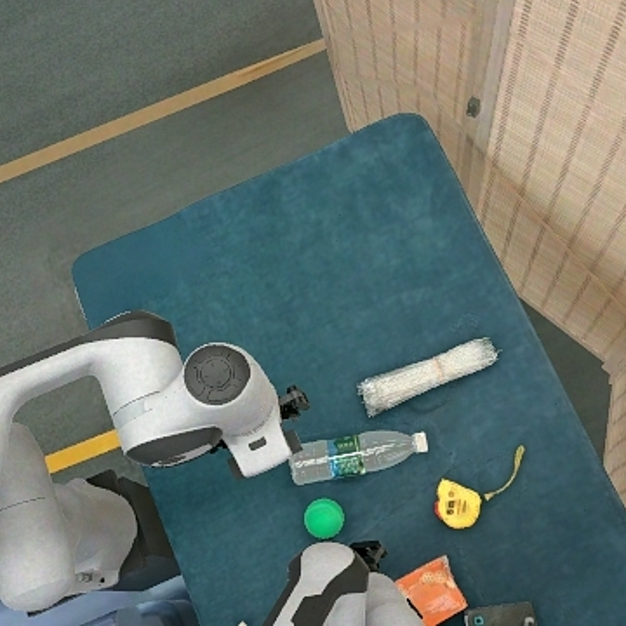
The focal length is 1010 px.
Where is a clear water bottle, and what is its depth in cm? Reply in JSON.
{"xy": [372, 447], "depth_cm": 162.1}
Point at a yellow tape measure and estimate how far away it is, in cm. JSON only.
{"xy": [459, 508], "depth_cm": 161.2}
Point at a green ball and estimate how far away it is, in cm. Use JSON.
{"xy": [324, 513], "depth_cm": 160.1}
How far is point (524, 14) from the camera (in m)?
1.440
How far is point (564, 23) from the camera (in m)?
1.385
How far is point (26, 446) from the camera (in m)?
1.341
